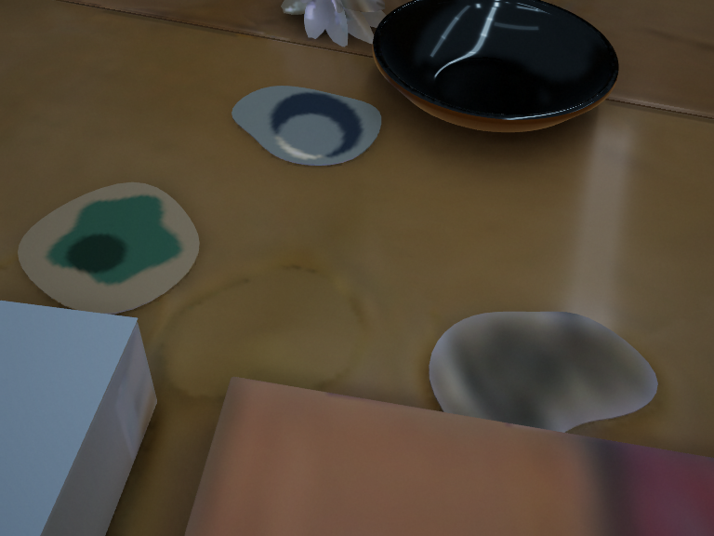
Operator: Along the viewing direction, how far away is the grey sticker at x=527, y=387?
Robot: 247 millimetres
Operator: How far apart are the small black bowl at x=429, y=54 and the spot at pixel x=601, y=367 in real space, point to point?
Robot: 173 millimetres
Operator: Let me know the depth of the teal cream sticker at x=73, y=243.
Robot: 286 millimetres
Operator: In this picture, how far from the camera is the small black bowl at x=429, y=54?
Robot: 365 millimetres
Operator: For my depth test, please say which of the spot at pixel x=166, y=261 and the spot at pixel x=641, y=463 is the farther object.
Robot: the spot at pixel x=166, y=261
